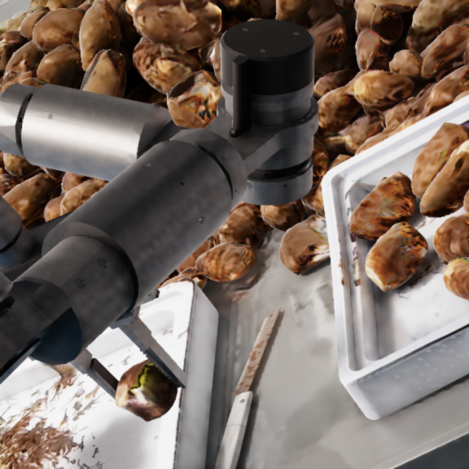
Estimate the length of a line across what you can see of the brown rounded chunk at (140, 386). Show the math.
True size ~ 5.0 cm
Opposite edges: (121, 376), (173, 404)
Apparent size = sqrt((173 - 121)**2 + (404 - 376)**2) = 59 px
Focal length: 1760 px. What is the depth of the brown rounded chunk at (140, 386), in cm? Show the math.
Distance from the camera = focal length * true size / apparent size = 1760 * 5.0 / 59 = 149.2 cm
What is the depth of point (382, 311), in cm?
152.5
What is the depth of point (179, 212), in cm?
105.1
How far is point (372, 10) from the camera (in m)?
1.747
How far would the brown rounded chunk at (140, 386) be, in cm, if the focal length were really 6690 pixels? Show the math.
Distance from the camera = focal length * true size / apparent size = 6690 * 5.0 / 59 = 566.9 cm
